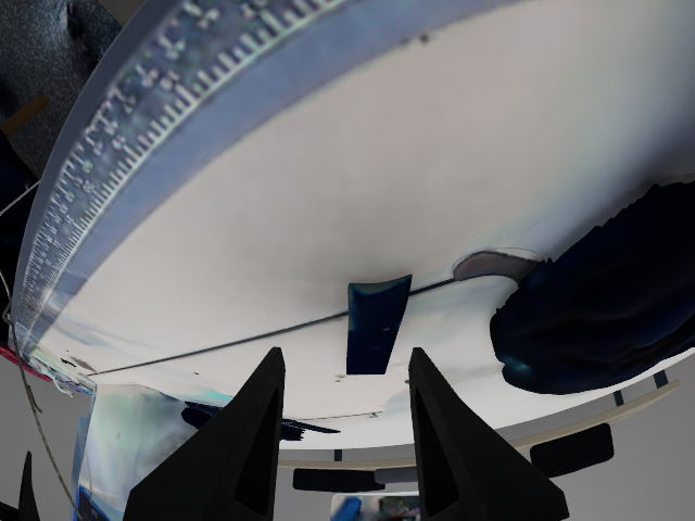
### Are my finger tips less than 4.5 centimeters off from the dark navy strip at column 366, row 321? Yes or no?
yes

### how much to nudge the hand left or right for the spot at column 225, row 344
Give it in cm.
left: 6.8 centimeters

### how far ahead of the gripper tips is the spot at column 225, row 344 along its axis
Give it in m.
about 0.032 meters

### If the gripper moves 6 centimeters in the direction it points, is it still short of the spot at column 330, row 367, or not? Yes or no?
no

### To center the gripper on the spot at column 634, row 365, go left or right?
right

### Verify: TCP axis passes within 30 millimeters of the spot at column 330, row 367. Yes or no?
no

